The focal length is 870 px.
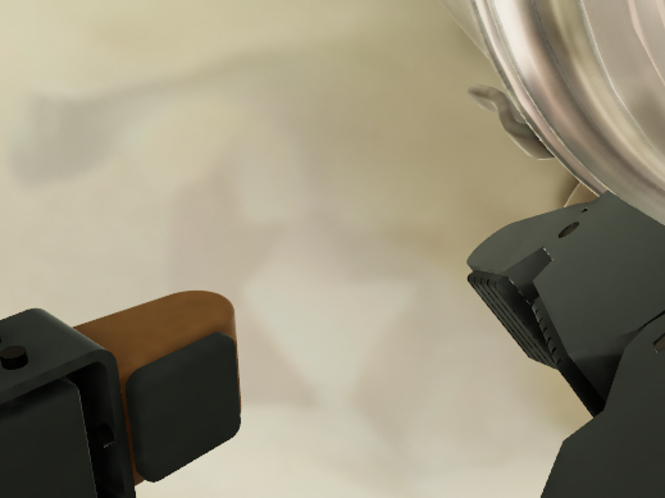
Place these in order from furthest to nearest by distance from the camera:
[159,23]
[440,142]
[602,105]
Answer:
[440,142] → [159,23] → [602,105]

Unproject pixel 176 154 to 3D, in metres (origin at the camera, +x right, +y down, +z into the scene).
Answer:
(-0.206, -0.125, 1.166)

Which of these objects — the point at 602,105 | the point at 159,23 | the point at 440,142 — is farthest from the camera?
the point at 440,142

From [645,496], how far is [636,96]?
269 mm

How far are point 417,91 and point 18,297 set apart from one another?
24.60 inches

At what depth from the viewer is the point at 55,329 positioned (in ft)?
0.463

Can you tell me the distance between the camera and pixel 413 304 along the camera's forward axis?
4.390 ft

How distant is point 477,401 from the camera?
4.778 ft

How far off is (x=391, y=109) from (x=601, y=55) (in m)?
0.881

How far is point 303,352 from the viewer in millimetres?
1356

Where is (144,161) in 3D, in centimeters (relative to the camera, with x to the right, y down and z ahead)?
(-24.8, -11.5, 116.6)

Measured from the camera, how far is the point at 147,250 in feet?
4.041

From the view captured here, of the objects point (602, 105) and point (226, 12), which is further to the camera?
point (226, 12)

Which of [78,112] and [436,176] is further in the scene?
[436,176]

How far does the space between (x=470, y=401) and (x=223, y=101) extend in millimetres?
664

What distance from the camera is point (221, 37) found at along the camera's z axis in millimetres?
1098

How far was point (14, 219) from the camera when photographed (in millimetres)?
1183

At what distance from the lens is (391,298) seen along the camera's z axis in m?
1.328

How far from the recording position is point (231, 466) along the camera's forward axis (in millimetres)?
1454

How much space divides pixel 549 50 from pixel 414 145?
0.886 m

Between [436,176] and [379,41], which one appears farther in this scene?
[436,176]

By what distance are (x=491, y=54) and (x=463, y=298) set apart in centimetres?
102.2

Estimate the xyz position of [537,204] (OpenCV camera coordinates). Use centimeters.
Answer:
(30.4, -6.6, 127.8)
